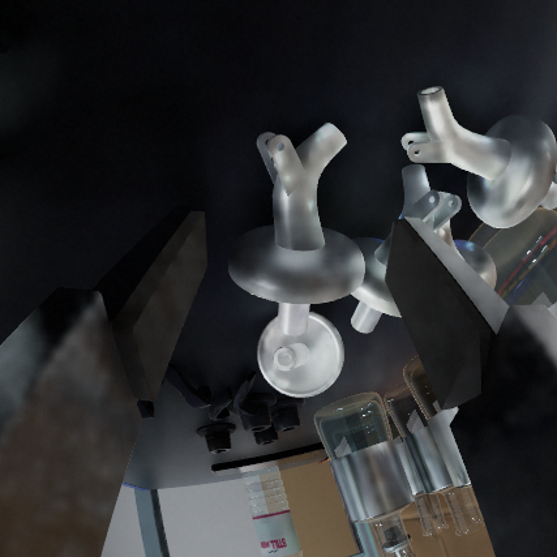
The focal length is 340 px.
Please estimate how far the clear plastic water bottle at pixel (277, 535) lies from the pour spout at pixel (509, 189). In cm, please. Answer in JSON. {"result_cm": 53.2}
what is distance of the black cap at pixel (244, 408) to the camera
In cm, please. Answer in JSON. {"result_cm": 19.4}
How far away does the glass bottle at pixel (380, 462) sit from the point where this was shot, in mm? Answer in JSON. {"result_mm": 234}
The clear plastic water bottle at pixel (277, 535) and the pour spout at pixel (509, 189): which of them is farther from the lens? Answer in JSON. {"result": "clear plastic water bottle"}
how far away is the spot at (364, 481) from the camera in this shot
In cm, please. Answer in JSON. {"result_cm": 22.7}
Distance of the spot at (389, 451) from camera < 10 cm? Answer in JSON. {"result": false}
